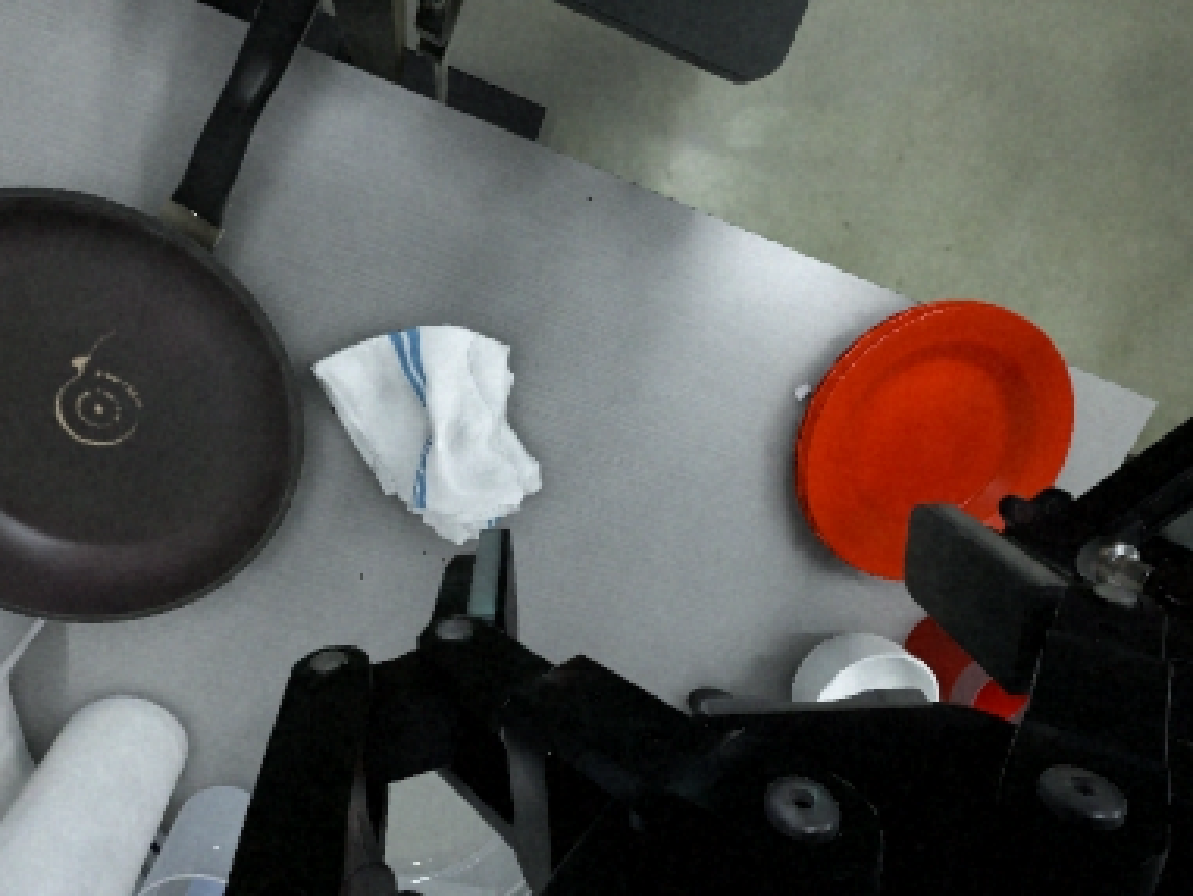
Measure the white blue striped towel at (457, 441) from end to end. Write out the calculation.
Actual size ≈ 15.7 cm
Edges: (395, 332), (501, 516)
Apparent size = √((501 − 395)² + (516 − 332)²) = 212 px
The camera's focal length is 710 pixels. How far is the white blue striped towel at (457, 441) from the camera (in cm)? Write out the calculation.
Depth = focal length × actual size / apparent size = 710 × 15.7 / 212 = 52.6 cm
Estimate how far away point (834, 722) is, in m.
0.090
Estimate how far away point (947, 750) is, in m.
0.084
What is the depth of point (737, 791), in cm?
6.9
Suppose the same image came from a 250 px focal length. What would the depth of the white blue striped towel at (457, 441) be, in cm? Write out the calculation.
Depth = focal length × actual size / apparent size = 250 × 15.7 / 212 = 18.5 cm
